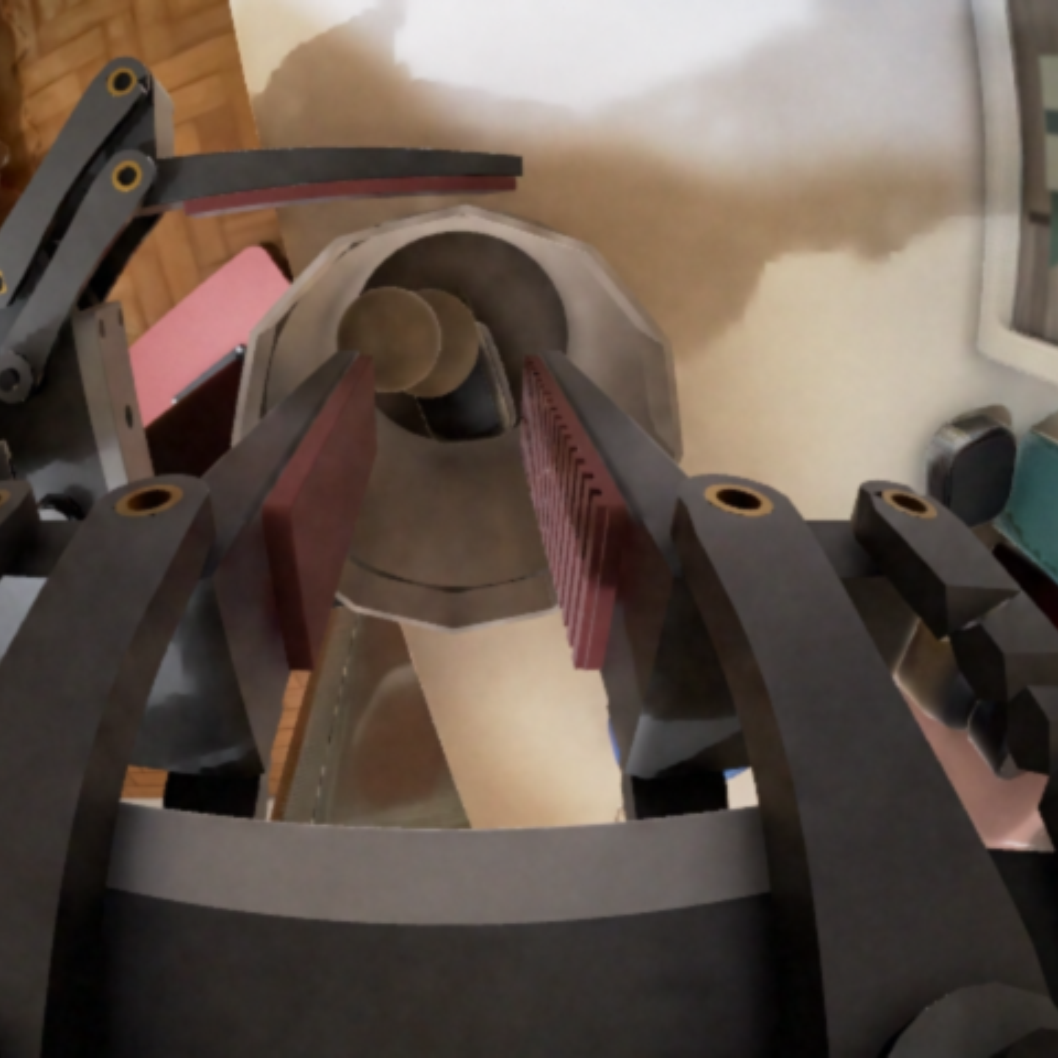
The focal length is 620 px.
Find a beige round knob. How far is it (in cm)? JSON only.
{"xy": [435, 329], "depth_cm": 14.0}
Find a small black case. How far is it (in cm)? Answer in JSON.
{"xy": [977, 452], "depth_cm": 18.2}
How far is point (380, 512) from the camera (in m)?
0.14
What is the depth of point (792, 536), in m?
0.04
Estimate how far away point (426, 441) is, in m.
0.19
